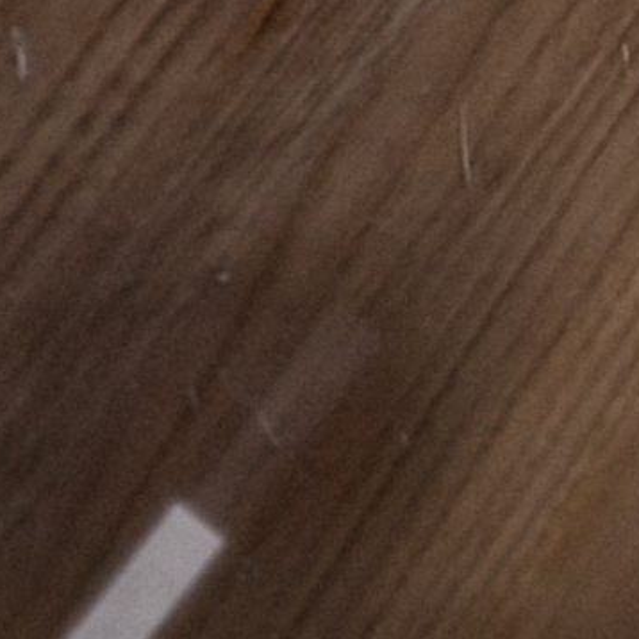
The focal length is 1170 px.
In this image, the depth of the spot at (93, 20) is roughly 8.6 inches.
The depth of the spot at (404, 504) is 9.1 inches.
Measured in 3D, the distance from the spot at (575, 52) to the spot at (614, 404) is 2.9 inches.
A straight line from the spot at (93, 20) to the spot at (638, 2) would be 4.5 inches long.
